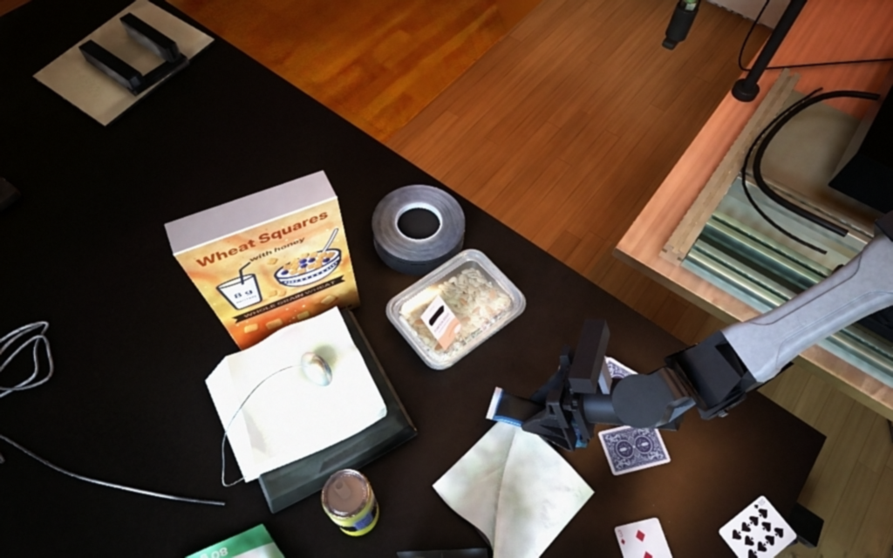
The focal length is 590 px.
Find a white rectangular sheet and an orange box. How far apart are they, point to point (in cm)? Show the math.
White rectangular sheet: at (496, 492), depth ~ 80.3 cm
Orange box: at (255, 261), depth ~ 73.4 cm
Difference in the image plane ~ 43.7 cm
Depth difference = 80.3 - 73.4 = 6.9 cm
Total distance = sqrt(difference in the image plane**2 + depth difference**2) = sqrt(43.7**2 + 6.9**2) = 44.2 cm
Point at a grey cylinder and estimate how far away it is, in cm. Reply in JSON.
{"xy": [402, 268], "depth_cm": 97.1}
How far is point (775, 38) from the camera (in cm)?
112.8
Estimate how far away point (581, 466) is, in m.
0.837
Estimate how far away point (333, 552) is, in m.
0.771
